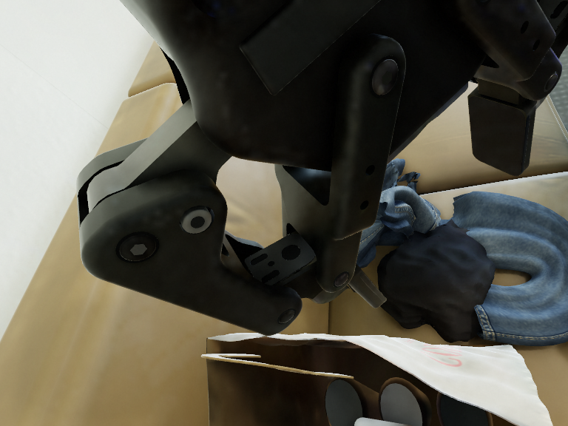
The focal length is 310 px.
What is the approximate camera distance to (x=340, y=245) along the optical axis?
0.081 meters

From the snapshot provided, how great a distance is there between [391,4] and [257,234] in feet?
1.388

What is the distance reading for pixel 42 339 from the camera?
325 mm

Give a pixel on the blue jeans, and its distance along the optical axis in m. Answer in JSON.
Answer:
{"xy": [504, 234], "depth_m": 0.492}

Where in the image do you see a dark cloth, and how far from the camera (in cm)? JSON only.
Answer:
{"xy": [443, 259], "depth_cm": 49.3}

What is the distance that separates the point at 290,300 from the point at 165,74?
52.5cm

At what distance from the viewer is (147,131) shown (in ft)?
1.453

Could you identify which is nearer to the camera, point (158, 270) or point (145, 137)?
point (158, 270)

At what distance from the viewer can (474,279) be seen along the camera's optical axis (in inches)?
18.34

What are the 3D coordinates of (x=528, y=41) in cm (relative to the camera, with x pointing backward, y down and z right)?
(-6.5, -3.8, 5.5)

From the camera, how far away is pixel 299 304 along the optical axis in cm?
8.7

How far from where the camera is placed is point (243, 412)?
0.301 meters

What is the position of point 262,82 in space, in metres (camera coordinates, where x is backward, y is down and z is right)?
(-0.050, -0.021, -0.003)

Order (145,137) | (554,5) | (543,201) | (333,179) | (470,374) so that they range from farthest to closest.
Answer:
(543,201) → (145,137) → (470,374) → (554,5) → (333,179)

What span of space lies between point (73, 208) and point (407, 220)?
516mm

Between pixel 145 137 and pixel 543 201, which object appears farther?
pixel 543 201

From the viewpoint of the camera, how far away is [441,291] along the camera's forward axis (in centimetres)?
48.2

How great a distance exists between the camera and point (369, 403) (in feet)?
1.091

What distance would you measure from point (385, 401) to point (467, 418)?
74mm
